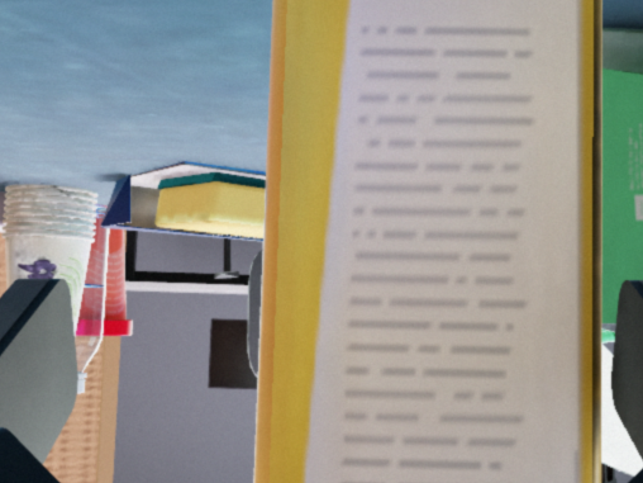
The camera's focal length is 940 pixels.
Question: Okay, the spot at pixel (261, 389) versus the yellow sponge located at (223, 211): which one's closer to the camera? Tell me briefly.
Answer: Should be the spot at pixel (261, 389).

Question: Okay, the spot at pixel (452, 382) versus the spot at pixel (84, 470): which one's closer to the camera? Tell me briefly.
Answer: Should be the spot at pixel (452, 382).

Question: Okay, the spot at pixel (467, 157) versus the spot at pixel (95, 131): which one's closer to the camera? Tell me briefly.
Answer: Should be the spot at pixel (467, 157).

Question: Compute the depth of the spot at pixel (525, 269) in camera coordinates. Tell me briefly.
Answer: 14.6 centimetres or so.

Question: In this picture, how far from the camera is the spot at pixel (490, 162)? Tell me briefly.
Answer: Depth: 14.8 centimetres.

